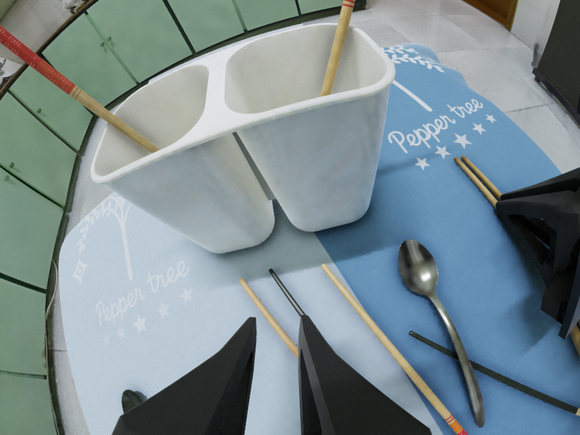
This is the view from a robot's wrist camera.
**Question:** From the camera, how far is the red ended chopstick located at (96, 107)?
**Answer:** The red ended chopstick located at (96, 107) sits about 10.8cm away.

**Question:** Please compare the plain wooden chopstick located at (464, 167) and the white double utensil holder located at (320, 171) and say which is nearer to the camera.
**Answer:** The white double utensil holder, by the look of it.

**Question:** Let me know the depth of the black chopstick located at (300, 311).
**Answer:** 16.7cm or so.

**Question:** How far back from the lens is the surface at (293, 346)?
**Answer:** About 15.7cm from the camera.

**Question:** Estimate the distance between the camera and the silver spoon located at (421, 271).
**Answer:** Close to 16.2cm.

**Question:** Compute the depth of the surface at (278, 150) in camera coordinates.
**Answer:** That's 10.6cm.

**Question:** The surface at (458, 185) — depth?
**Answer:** It's about 18.2cm away.

